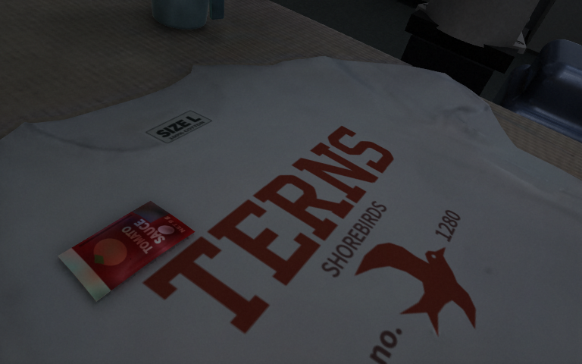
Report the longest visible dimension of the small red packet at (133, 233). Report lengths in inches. 2.5in.
